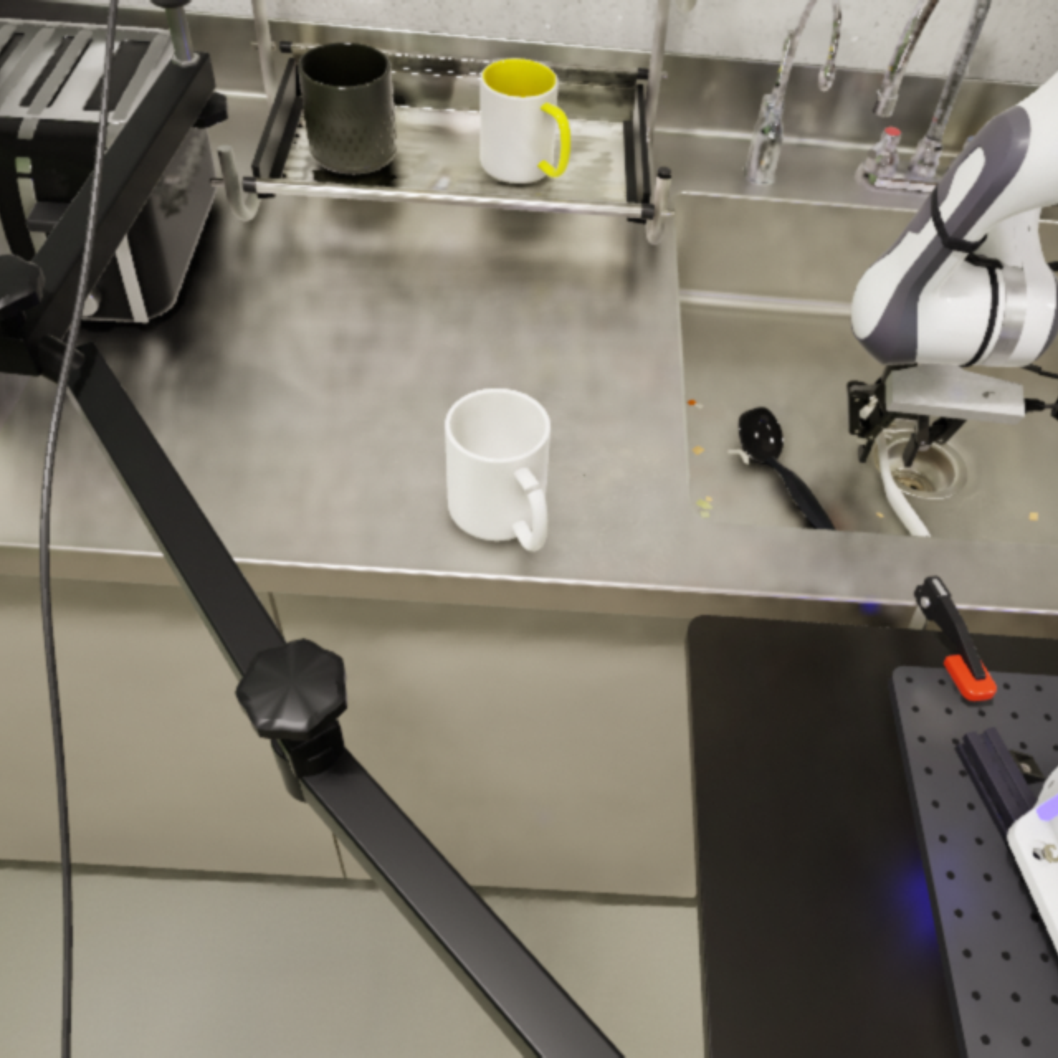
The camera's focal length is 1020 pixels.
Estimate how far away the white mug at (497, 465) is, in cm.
85.2
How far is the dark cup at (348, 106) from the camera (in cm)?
106.6
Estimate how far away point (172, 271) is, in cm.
100.2
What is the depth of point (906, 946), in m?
0.663
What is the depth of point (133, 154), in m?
0.529
